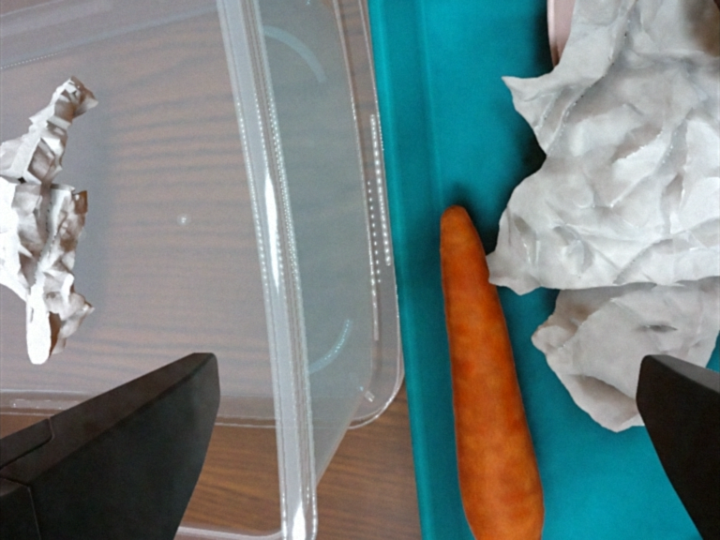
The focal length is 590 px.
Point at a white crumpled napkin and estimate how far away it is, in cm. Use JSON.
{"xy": [47, 232], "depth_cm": 24.4}
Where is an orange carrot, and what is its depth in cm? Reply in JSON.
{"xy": [516, 484], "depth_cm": 20.5}
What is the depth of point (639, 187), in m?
0.16
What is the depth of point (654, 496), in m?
0.21
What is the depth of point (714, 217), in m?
0.17
